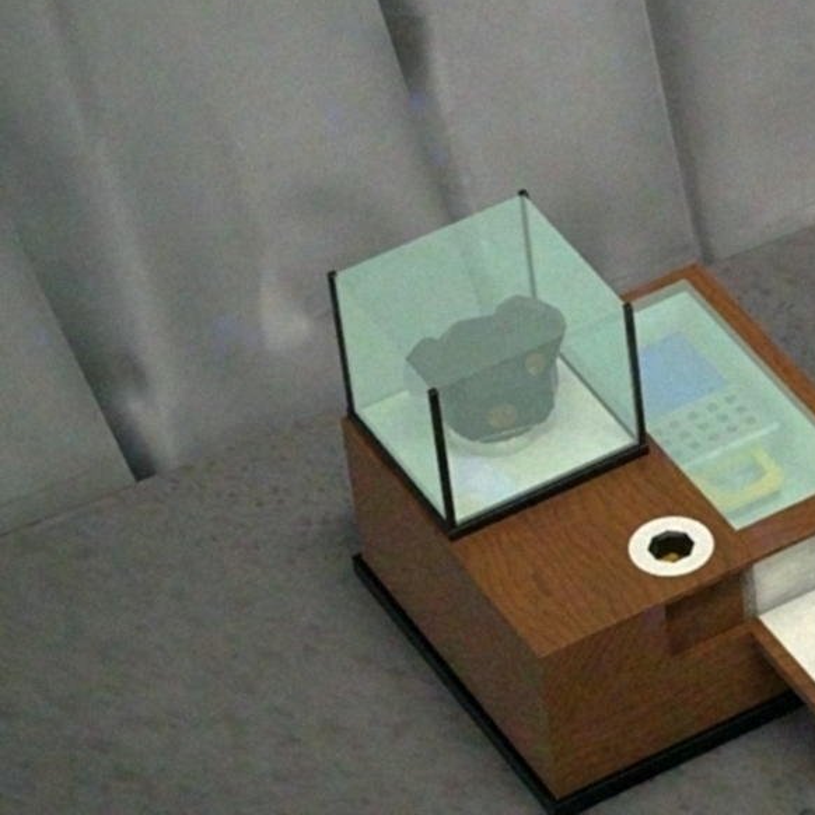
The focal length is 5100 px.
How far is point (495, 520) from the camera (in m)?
1.814
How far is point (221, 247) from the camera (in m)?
1.970
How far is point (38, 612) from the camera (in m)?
1.912
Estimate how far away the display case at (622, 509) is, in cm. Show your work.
True span ~ 21.0 cm
Edge pixels: (479, 212), (733, 739)
Span in pixels = sqrt((733 - 479)**2 + (739 - 212)**2) = 585 px
Depth = focal length * true span / span in pixels = 5100 * 21.0 / 585 = 183.1 cm
